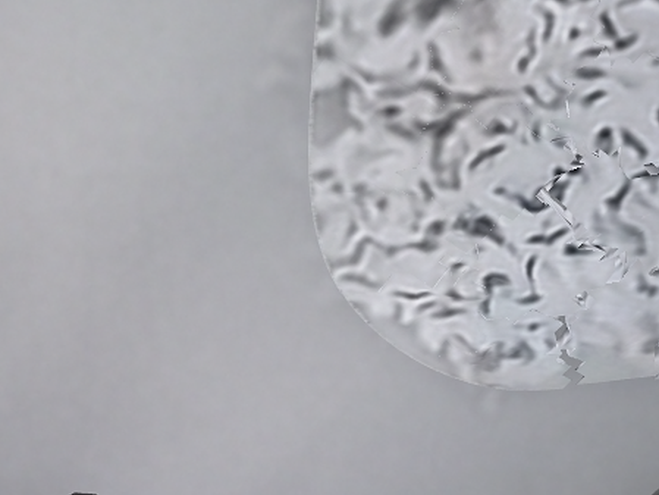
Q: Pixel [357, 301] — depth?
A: Roughly 15.4 centimetres.
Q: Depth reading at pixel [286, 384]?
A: Roughly 16.3 centimetres.
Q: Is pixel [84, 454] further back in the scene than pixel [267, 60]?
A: Yep.
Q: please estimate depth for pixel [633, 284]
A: Roughly 14.8 centimetres.
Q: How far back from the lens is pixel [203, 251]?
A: Roughly 15.1 centimetres.
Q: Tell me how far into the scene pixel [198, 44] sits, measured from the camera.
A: Roughly 13.6 centimetres.
